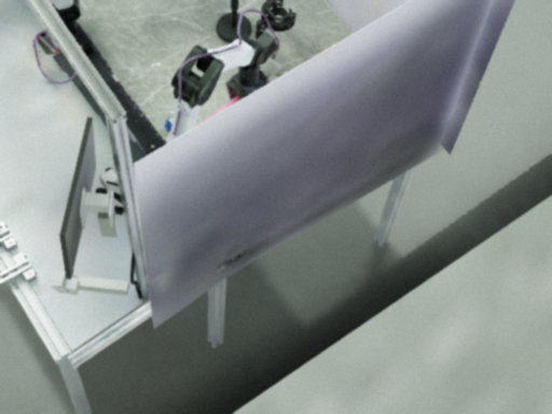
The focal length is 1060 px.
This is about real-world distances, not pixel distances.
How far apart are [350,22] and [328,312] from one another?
101.7cm

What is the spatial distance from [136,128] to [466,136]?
1483 mm

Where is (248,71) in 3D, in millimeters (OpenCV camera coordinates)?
(-76, -375, 2929)

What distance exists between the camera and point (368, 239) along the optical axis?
3.817 m

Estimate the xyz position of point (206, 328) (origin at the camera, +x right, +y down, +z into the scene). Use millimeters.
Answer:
(-239, 416, 3624)

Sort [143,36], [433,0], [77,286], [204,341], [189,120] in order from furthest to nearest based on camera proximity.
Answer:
[204,341], [143,36], [189,120], [77,286], [433,0]

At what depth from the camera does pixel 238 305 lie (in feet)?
12.038

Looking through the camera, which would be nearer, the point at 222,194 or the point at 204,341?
the point at 222,194

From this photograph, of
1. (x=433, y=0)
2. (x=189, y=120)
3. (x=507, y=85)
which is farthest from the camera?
(x=507, y=85)

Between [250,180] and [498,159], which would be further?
[498,159]

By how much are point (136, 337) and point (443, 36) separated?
1.598 metres

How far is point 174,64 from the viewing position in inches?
126.46

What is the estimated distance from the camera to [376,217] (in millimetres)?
3861

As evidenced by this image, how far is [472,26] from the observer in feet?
8.688

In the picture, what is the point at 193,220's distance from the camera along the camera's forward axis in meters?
2.517

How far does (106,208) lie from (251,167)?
38.6cm

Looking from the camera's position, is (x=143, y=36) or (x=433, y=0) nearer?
(x=433, y=0)

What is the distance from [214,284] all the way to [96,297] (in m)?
0.343

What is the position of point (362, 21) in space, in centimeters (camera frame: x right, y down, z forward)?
(26.6, -57.1, 323.9)

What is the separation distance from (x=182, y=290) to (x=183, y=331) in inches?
30.81

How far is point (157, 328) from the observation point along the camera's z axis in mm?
3613

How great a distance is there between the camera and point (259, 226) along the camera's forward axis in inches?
112.49

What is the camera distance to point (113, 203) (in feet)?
7.525
